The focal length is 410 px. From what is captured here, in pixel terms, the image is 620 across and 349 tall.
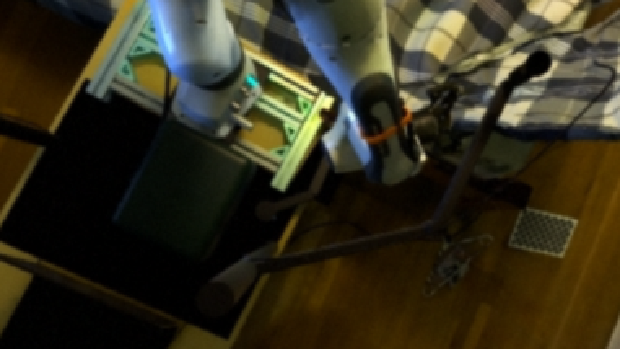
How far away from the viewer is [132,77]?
1.081 meters

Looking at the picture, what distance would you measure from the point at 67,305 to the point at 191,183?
427 millimetres

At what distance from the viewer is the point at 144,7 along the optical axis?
1.109 metres

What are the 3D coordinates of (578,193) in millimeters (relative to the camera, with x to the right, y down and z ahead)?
(1347, 92, 1809)

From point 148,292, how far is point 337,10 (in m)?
0.876

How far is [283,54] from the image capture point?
4.014ft

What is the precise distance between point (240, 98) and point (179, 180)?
0.237m

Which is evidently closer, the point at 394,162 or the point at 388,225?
the point at 394,162

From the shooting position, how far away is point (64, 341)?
1.030 meters

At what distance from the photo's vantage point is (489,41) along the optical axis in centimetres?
119.9

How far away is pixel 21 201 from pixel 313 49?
90.1 centimetres

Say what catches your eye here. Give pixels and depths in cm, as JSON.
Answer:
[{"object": "green box", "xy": [187, 206], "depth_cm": 95.8}, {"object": "rectangular patterned panel", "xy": [532, 227], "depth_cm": 174.9}]

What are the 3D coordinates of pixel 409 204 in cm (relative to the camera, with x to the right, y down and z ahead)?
(47.7, 14.6, 180.4)

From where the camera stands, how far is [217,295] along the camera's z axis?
39.6cm

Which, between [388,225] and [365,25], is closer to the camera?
[365,25]

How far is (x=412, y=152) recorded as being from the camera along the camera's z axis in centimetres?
60.9

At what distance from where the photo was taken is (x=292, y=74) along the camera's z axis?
1082 mm

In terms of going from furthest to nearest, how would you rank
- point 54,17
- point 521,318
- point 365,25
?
point 54,17 > point 521,318 > point 365,25
